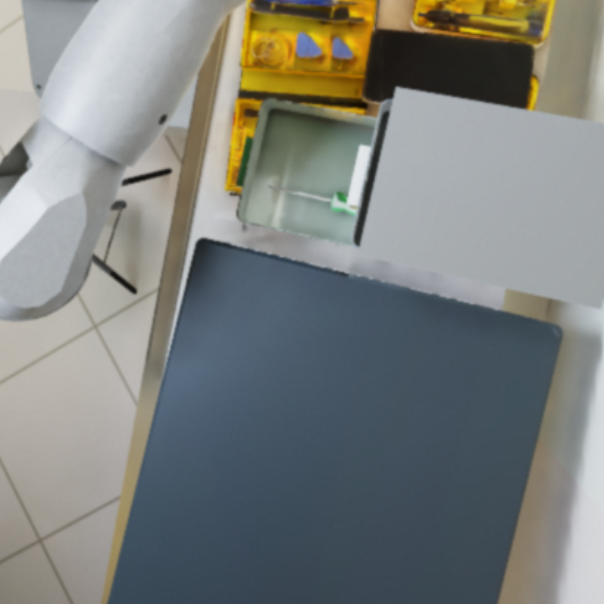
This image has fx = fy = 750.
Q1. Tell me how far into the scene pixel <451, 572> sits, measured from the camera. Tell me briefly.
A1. It's roughly 729 millimetres from the lens.

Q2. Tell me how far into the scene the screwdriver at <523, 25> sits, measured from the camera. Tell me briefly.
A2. It's roughly 814 millimetres from the lens.

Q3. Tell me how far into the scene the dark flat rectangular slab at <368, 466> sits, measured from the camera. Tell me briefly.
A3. It's roughly 731 millimetres from the lens.

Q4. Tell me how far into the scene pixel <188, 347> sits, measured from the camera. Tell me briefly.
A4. It's roughly 741 millimetres from the lens.

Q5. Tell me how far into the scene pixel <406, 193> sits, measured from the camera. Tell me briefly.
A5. It's roughly 618 millimetres from the lens.

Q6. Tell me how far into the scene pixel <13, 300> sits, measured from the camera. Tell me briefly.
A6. It's roughly 599 millimetres from the lens.

